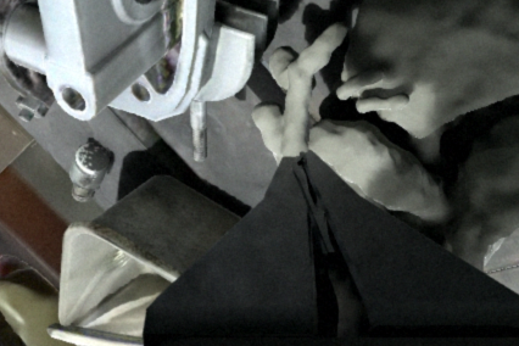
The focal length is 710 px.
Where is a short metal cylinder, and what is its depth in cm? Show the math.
Position in the image: (96, 163)
Opposite edges: (70, 166), (104, 177)
Span in pixels = sqrt((104 - 70)**2 + (177 - 166)**2) = 36 px
Real span ~ 1.9 cm
Distance from the camera = focal length * real span / span in pixels = 710 * 1.9 / 36 = 37.5 cm
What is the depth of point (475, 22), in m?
0.218
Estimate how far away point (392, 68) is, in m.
0.231
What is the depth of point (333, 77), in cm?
28.7
